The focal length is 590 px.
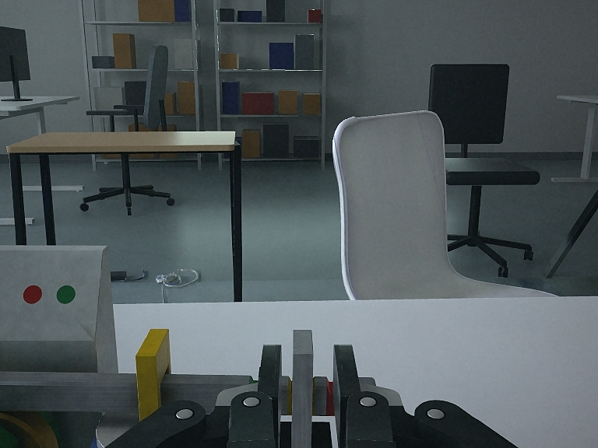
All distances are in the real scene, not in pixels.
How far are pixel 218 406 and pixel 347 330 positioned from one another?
381mm

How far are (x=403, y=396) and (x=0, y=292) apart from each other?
28.8cm

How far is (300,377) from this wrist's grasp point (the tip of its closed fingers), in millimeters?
17

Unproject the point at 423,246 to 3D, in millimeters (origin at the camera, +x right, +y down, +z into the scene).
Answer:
(329, 60, 1564)

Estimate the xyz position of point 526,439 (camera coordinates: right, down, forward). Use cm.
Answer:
(15.0, 14.3, 39.2)

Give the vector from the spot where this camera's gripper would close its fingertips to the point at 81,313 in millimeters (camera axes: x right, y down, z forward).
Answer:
(-107, -10, 64)

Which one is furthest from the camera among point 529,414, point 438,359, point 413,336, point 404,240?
point 404,240

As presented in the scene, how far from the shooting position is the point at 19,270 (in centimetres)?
28.9

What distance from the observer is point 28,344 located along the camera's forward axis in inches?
11.05

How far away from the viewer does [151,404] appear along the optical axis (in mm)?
237

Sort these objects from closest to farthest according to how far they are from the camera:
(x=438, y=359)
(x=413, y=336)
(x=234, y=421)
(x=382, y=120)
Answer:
(x=234, y=421), (x=438, y=359), (x=413, y=336), (x=382, y=120)

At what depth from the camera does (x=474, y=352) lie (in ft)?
1.677

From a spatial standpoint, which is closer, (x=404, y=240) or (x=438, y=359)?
(x=438, y=359)

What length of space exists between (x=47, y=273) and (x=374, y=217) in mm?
1145

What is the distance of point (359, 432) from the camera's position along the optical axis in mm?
159

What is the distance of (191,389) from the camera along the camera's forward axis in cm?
24.3

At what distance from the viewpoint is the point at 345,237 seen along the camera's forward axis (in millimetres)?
1275

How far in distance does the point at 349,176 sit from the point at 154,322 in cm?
79.1

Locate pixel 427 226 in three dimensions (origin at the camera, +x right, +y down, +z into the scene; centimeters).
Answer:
(34.0, 0.7, 157.0)

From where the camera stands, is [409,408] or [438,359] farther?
[438,359]

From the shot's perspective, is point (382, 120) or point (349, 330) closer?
point (349, 330)

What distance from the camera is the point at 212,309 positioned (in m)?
0.601

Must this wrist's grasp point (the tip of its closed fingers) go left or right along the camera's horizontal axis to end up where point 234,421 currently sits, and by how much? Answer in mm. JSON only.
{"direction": "left", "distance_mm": 21}

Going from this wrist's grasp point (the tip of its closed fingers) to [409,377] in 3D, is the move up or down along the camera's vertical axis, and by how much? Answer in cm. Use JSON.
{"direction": "down", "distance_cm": 6.8}

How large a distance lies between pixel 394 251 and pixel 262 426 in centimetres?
133.3

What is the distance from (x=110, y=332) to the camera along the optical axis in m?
0.303

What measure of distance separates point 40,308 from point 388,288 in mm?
1191
